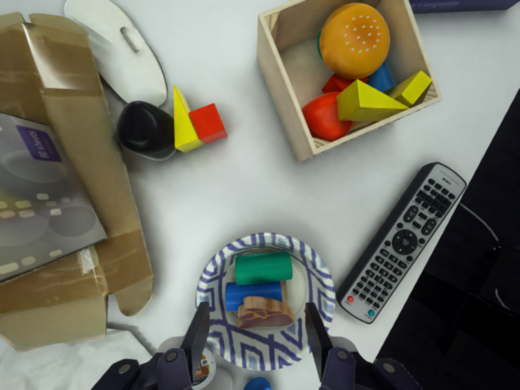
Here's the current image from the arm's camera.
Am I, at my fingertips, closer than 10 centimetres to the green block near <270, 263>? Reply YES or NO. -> YES.
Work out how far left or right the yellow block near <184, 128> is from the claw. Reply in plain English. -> It's 7.7 centimetres to the left.
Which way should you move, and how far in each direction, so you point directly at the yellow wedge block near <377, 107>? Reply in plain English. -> It needs 10.5 centimetres to the right and 15.8 centimetres up.
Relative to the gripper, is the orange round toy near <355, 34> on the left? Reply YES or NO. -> NO.
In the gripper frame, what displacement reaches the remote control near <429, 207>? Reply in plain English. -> In the end effector's own frame, reaching the remote control near <429, 207> takes a move of 19.8 centimetres to the right, 6.1 centimetres up and 8.9 centimetres forward.
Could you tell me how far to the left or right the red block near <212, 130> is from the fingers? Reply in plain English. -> Around 4.8 centimetres to the left.
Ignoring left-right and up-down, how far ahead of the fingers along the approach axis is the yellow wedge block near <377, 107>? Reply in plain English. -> Approximately 4.4 centimetres.
